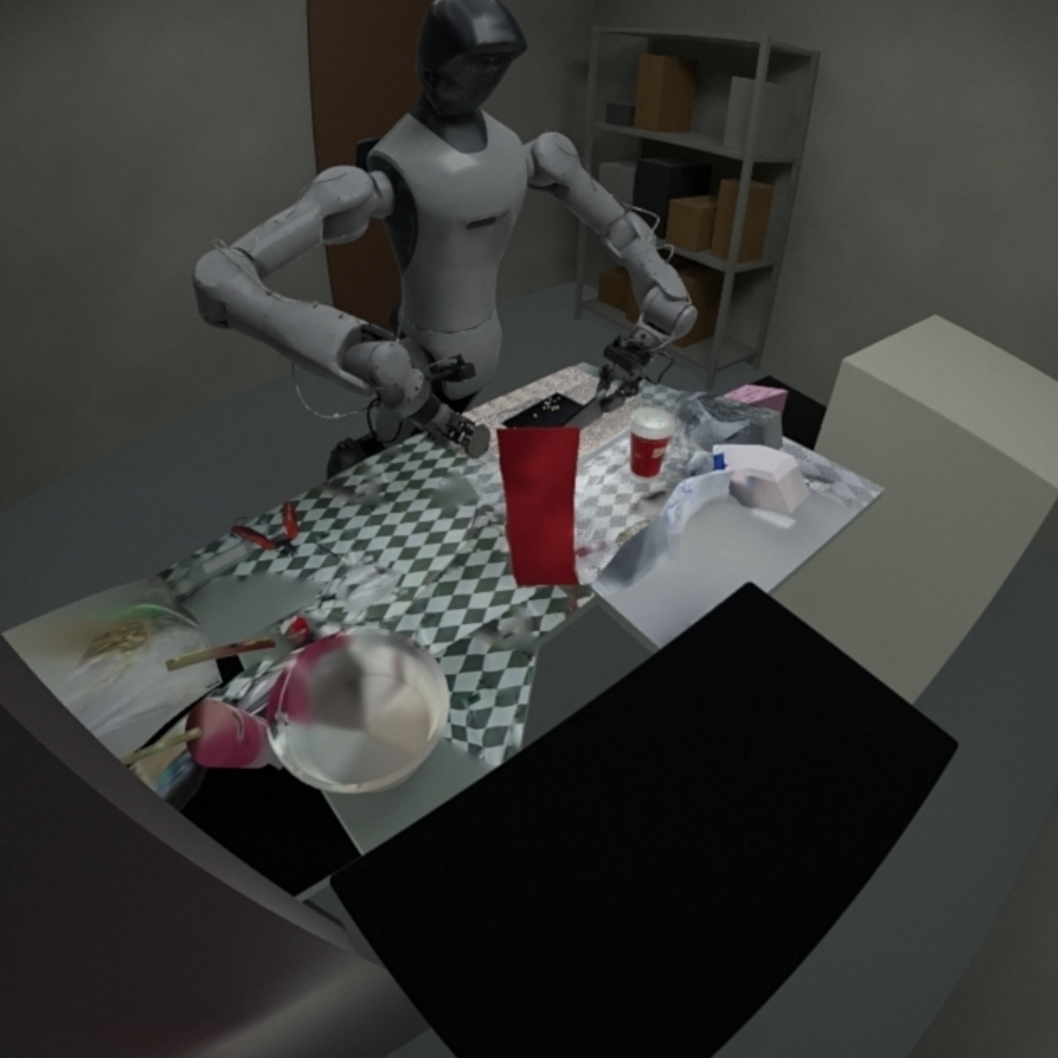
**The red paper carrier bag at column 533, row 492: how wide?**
4.0 in or so.

